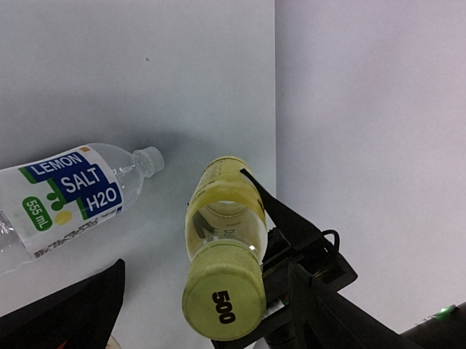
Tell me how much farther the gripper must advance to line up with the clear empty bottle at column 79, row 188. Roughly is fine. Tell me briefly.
I'd say 8cm.
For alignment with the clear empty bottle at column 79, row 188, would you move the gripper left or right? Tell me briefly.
Left, judging by the image.
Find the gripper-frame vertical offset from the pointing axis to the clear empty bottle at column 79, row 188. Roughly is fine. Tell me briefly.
About 1cm up.
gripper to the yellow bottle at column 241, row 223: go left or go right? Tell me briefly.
From what I can see, right.
